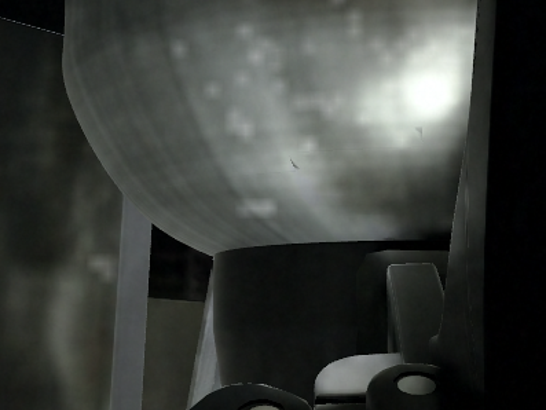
How much farther from the viewer is the point at (205, 182) than the point at (328, 73)? Answer: by 2.4 centimeters
How much farther from the viewer is the point at (167, 357) than the point at (43, 61)? Answer: by 36.1 centimeters
How much farther from the viewer is the point at (52, 40) than the point at (462, 347)? Answer: by 29.8 centimeters
If I'm looking through this camera, how far away is the point at (461, 328)? Answer: Somewhere near 11.6 centimeters.
